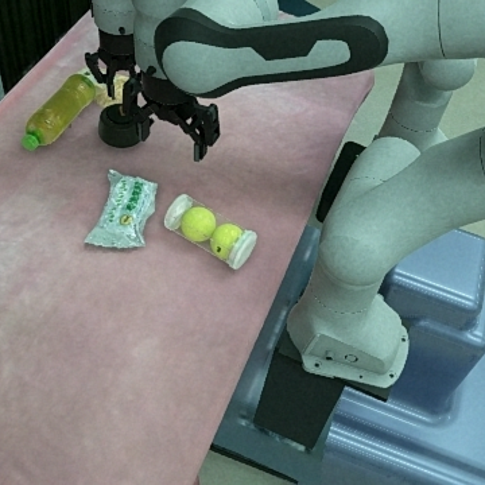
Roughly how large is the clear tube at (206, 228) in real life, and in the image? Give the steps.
Physical size ≈ 14.7 cm
Edge pixels: (169, 207), (235, 245)
Size in pixels = √((235 - 169)² + (245 - 207)²) = 76 px
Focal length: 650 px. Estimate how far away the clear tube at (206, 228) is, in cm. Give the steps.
Depth = focal length × physical size / size in pixels = 650 × 14.7 / 76 = 125.7 cm
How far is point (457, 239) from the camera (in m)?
1.332
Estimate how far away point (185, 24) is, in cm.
67.4
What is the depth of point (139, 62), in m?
0.835
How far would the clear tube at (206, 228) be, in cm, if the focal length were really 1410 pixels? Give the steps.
Depth = focal length × physical size / size in pixels = 1410 × 14.7 / 76 = 272.7 cm
